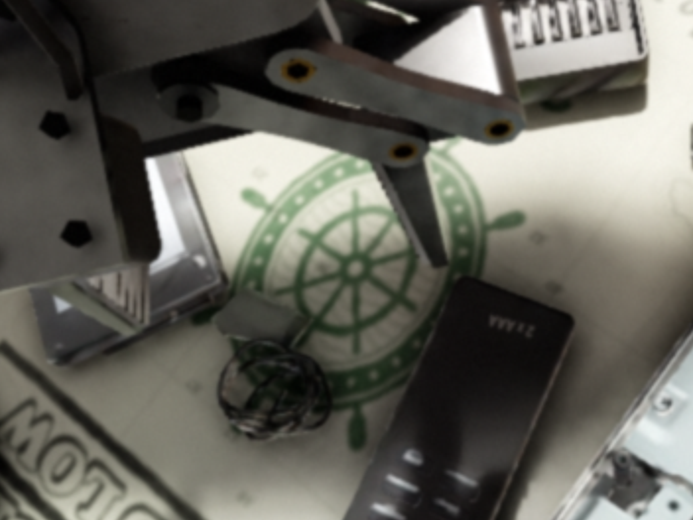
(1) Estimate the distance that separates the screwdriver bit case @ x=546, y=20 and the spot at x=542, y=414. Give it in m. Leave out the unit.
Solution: 0.147
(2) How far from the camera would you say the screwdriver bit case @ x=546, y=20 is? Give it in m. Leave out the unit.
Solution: 0.316
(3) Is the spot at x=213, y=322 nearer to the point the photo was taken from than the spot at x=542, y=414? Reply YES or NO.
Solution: NO
